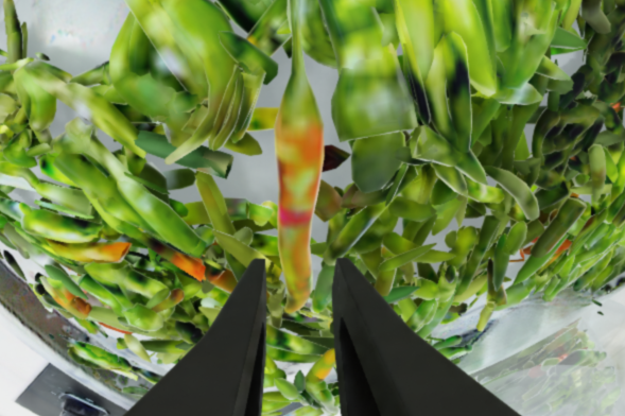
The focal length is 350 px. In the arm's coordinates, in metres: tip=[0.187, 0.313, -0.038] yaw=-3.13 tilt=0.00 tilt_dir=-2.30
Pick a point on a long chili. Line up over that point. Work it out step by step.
Long chili: pixel (290, 155)
Going straight down, the gripper lands at: (298, 253)
Offset right in the image ≈ -0.003 m
Offset up in the image ≈ 0.032 m
Image right, in the arm's axes = (cos(yaw), sin(yaw)) = (cos(-3.13), sin(-3.13)) = (-1.000, -0.012)
Image up, in the arm's axes = (-sin(yaw), cos(yaw)) = (0.012, -1.000)
Move = offset right * image right + offset up * image up = -0.003 * (-1.000, -0.012) + 0.032 * (0.012, -1.000) = (0.003, -0.032) m
Goal = tip + move = (0.187, 0.313) + (0.003, -0.032) = (0.190, 0.281) m
Distance to move = sqrt(0.003^2 + (-0.032)^2) = 0.032 m
Lined up to begin with (within 0.02 m)? 0.032 >= 0.02, so no
